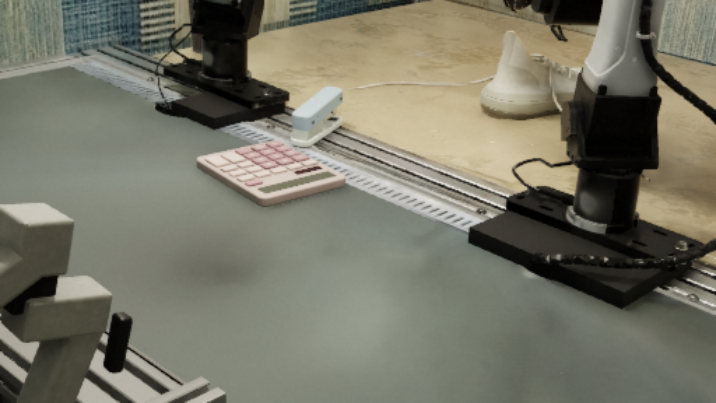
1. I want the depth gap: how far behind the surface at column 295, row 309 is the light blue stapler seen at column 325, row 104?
39.0 cm
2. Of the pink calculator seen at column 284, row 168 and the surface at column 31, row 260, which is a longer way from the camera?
the pink calculator seen at column 284, row 168
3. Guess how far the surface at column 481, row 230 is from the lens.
106.8 cm
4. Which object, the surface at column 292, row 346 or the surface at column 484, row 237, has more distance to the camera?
the surface at column 484, row 237
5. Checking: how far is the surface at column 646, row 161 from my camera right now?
103.8 cm
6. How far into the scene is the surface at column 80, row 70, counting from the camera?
155.8 cm
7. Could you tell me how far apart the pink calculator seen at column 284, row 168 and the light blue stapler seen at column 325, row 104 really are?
15.5 cm
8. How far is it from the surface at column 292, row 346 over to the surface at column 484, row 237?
27.1 cm
